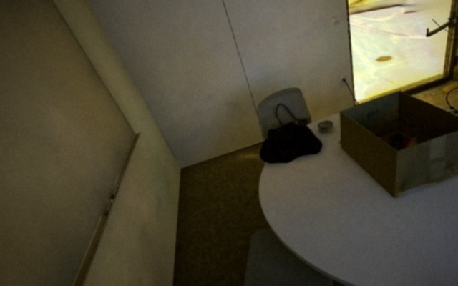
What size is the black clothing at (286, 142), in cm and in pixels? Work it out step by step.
Physical size ≈ 39.5 cm
Edges: (259, 151), (314, 134)
Apparent size = √((314 - 259)² + (151 - 134)²) = 58 px
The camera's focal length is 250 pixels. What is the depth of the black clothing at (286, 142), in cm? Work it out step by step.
Distance from the camera = focal length · physical size / apparent size = 250 · 39.5 / 58 = 170.3 cm
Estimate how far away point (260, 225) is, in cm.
221.8
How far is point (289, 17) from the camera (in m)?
2.590
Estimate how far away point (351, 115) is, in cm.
148.8
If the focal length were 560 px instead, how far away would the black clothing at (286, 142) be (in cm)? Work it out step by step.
Distance from the camera = focal length · physical size / apparent size = 560 · 39.5 / 58 = 381.4 cm
